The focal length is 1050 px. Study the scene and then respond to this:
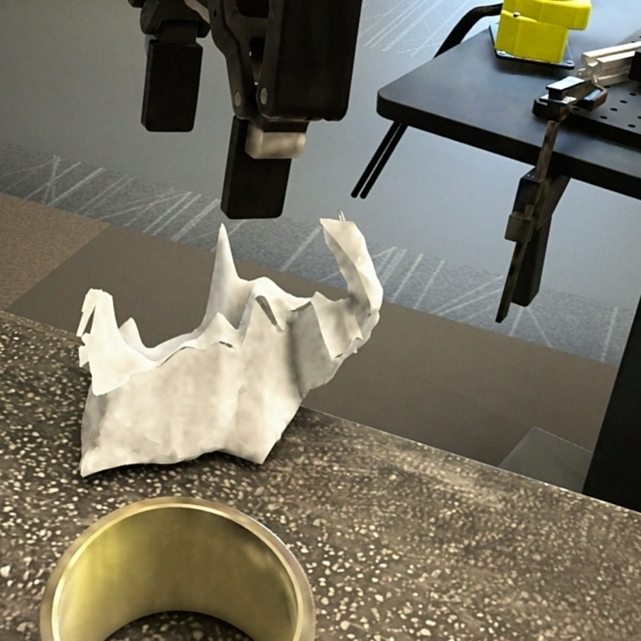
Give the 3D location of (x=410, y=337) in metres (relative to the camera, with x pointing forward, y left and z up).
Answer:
(2.080, -0.177, -0.034)

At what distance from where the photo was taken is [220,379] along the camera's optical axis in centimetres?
42.8

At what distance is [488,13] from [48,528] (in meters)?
0.887

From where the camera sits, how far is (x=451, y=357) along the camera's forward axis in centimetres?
203.7

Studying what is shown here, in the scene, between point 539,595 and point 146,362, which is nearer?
point 539,595

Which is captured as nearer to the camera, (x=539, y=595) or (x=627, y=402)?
(x=539, y=595)

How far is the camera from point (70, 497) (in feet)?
1.313

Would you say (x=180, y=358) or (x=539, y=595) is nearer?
(x=539, y=595)

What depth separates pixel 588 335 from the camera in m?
2.170

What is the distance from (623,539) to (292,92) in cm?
21.9

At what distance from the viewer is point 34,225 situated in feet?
7.563

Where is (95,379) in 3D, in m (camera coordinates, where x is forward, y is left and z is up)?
(0.410, 0.087, -0.023)

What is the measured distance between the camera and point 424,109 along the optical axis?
94.5 cm

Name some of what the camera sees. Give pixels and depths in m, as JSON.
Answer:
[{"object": "hollow cylinder", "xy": [200, 554], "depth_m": 0.343}, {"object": "crumpled white paper", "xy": [157, 404], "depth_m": 0.421}]

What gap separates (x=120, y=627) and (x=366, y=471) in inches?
4.88

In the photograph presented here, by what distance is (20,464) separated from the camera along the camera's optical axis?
413 mm

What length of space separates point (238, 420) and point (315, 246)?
195.2cm

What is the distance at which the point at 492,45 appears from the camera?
1.104m
